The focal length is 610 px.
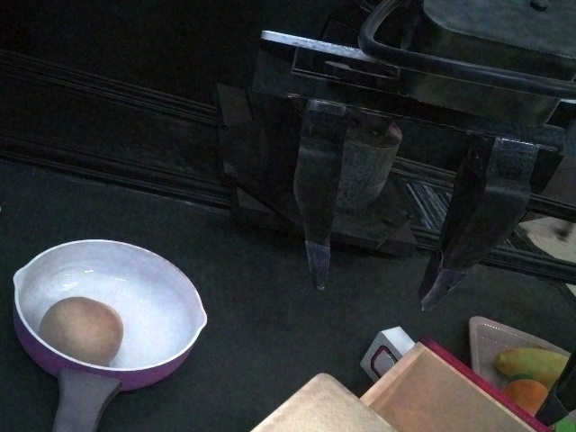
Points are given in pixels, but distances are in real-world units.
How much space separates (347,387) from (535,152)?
0.242 m

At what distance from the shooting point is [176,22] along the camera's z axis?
2.287ft

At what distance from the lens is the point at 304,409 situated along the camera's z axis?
25.9 cm

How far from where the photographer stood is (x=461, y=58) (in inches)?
6.50

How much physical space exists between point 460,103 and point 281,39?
3.82 inches

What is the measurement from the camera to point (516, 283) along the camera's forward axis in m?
0.666

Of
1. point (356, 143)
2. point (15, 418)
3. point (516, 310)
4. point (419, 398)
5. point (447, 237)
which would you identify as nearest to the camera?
point (447, 237)

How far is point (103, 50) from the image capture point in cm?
70.2

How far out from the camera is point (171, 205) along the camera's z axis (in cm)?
54.8

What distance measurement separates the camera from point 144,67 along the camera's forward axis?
0.726 m

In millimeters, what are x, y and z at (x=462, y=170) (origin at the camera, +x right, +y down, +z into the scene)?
(87, -23, 305)

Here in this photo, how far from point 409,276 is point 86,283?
311mm

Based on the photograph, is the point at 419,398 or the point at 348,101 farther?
the point at 419,398

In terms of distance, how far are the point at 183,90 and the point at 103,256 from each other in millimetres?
384

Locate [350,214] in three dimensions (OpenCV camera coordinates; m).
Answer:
(0.060, -0.001, 0.585)

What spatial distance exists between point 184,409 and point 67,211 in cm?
20.2

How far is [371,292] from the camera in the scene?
1.809 ft

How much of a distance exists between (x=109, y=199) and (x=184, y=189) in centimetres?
7.2

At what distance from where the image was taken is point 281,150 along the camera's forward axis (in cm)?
56.9

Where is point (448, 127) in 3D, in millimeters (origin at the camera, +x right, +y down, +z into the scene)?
(70, -38, 265)

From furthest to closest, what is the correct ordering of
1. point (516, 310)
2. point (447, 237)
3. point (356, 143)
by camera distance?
point (516, 310)
point (356, 143)
point (447, 237)

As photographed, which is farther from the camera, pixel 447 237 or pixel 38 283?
pixel 38 283

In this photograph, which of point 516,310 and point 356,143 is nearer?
point 356,143
